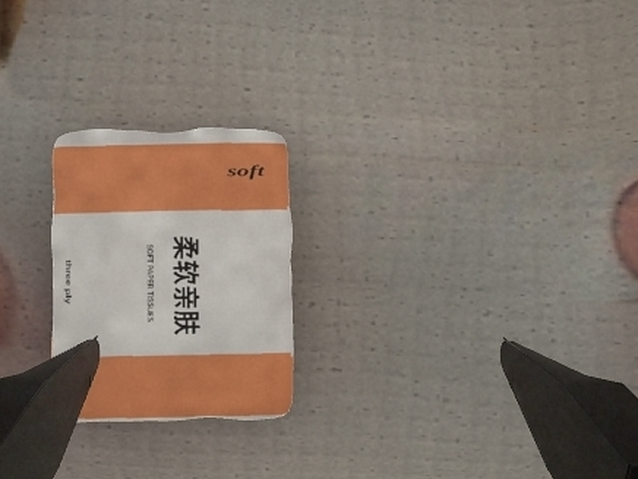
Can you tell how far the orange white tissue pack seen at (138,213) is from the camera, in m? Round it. 0.21
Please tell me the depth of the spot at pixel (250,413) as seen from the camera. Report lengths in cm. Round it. 21
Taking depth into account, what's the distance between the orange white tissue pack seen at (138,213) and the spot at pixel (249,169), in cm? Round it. 4
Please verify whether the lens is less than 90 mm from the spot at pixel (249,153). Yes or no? no
